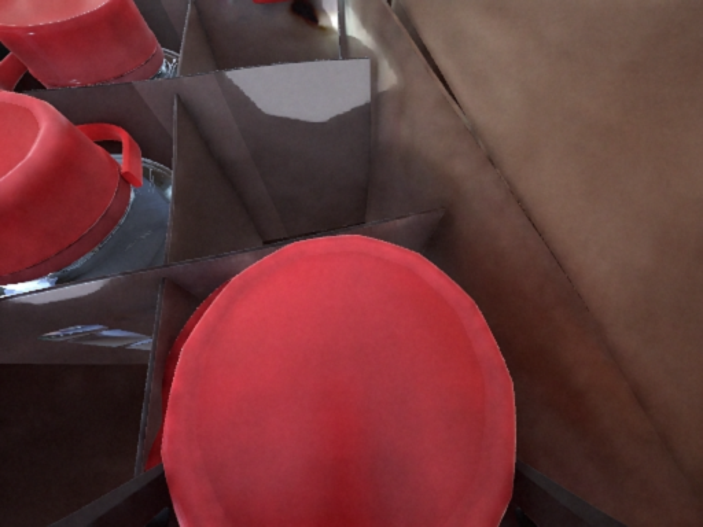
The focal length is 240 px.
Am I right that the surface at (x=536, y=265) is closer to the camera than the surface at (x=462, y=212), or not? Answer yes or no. yes
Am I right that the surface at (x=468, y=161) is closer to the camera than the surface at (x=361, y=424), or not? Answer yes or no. no
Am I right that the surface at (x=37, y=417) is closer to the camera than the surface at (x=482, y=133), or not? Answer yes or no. no
